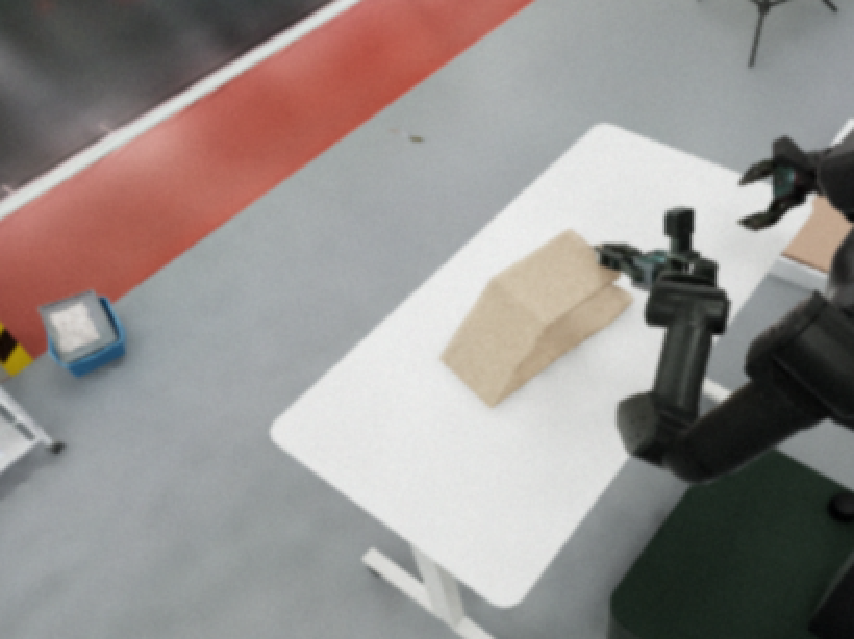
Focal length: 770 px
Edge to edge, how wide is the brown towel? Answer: Just about 0.21 metres.
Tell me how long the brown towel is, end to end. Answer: About 0.35 metres.
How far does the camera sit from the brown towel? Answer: I'd say 1.42 metres.
